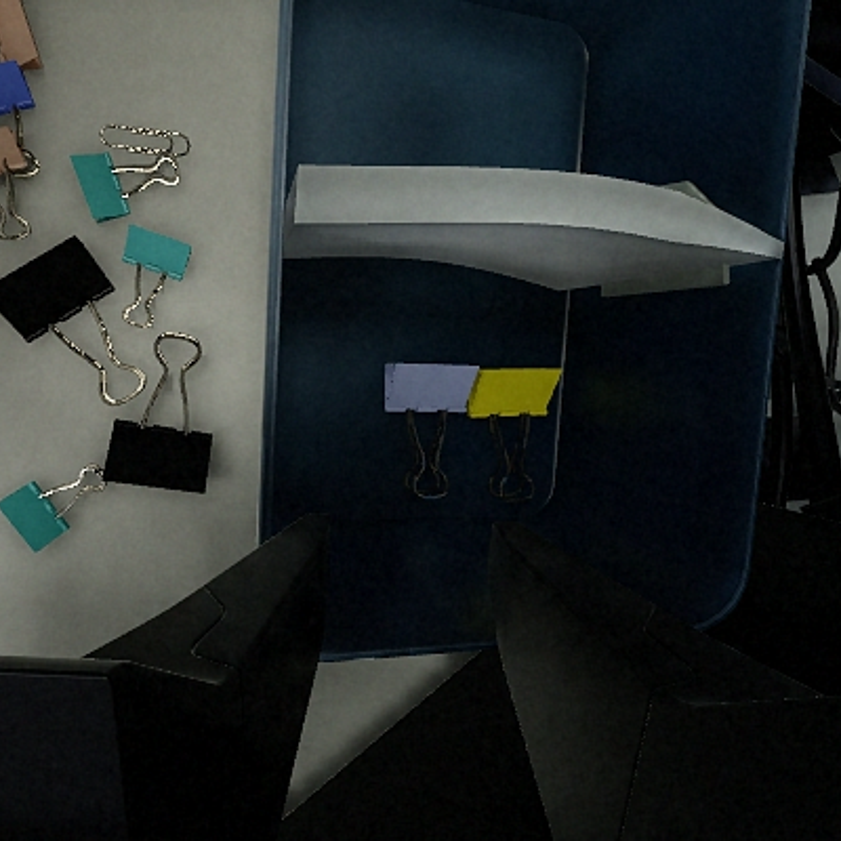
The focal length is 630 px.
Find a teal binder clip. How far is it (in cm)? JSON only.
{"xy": [165, 251], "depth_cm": 21.3}
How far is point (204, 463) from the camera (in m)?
0.220
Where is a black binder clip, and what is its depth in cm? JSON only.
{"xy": [181, 457], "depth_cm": 21.9}
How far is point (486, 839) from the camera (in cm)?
17.7
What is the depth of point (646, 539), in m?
0.207
